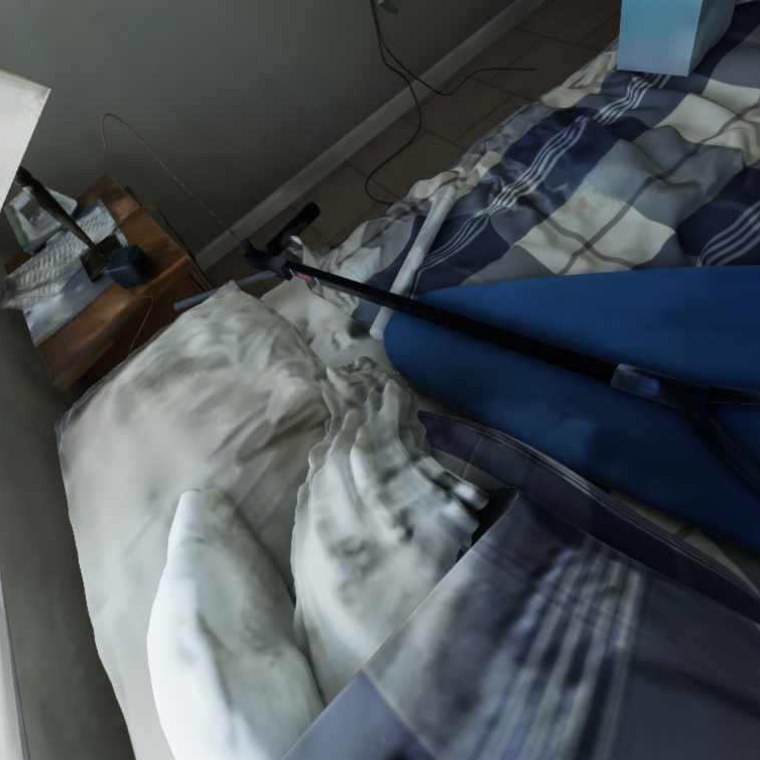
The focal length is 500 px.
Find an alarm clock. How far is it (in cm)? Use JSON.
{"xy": [133, 263], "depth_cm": 109.7}
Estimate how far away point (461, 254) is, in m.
0.768
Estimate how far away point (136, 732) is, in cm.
53.0
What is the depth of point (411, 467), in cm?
40.8
